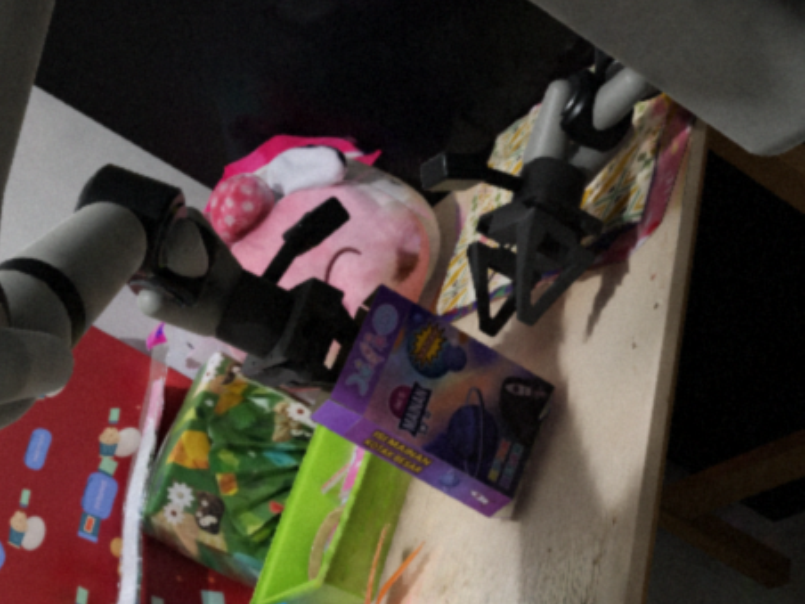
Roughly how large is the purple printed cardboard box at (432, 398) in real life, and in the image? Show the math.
True size ~ 17.5 cm
Edge pixels: (340, 348), (534, 455)
Size in pixels = sqrt((534 - 340)**2 + (455 - 348)**2) = 222 px
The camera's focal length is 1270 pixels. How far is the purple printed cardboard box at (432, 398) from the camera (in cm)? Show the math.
Distance = focal length * true size / size in pixels = 1270 * 17.5 / 222 = 100.1 cm
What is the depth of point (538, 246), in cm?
100.8
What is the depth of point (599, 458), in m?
0.929
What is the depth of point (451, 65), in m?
1.383
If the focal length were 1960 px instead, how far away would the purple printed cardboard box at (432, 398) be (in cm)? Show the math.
Distance = focal length * true size / size in pixels = 1960 * 17.5 / 222 = 154.5 cm
